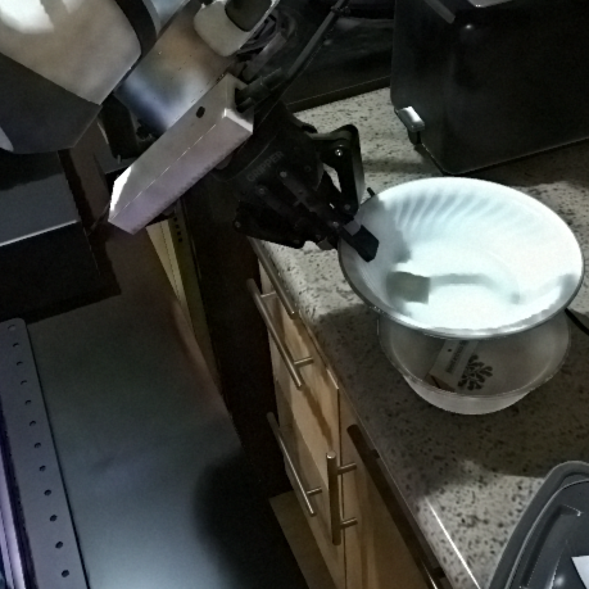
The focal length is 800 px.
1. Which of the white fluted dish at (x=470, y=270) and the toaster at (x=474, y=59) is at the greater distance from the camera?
toaster
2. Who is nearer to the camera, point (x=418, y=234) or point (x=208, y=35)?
point (x=208, y=35)
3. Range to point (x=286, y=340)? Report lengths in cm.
110.3
